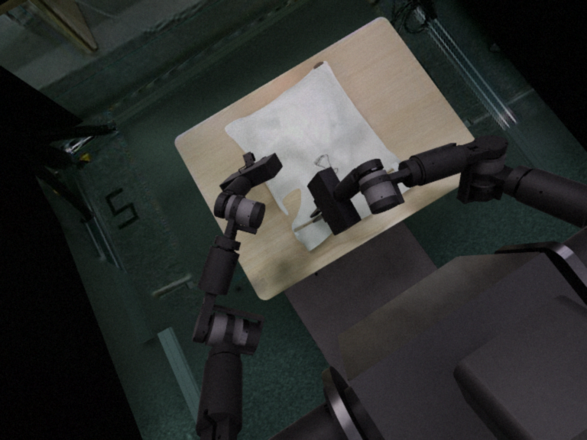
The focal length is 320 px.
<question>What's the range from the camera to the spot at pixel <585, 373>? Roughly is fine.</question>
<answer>The depth is 20 cm.</answer>
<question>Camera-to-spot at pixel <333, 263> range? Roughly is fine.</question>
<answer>The spot at pixel <333, 263> sits about 125 cm away.</answer>
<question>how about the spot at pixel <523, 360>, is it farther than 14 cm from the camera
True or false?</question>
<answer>True.</answer>
